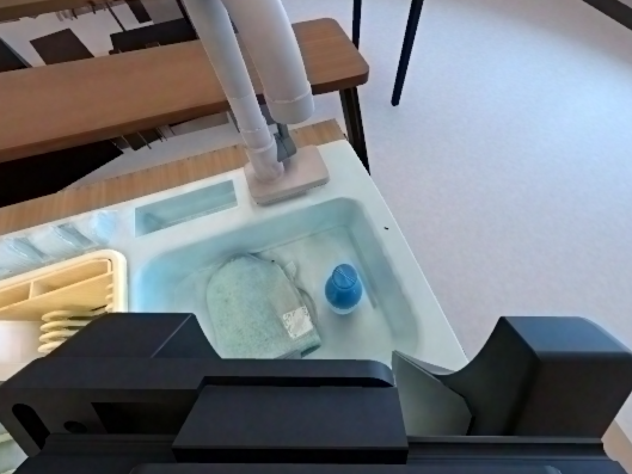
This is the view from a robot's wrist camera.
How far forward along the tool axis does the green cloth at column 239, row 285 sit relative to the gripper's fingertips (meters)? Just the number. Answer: 0.097
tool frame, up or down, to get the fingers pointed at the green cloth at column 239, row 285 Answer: down
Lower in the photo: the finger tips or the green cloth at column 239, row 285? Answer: the finger tips
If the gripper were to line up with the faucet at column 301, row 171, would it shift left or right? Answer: left
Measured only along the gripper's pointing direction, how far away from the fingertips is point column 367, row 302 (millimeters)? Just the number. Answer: 102
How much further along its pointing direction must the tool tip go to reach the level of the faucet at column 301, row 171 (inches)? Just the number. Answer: 5.7
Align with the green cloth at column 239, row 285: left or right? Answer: left
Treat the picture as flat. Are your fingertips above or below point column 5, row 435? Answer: above
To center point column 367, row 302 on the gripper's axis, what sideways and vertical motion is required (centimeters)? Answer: right by 2.1; down by 4.5
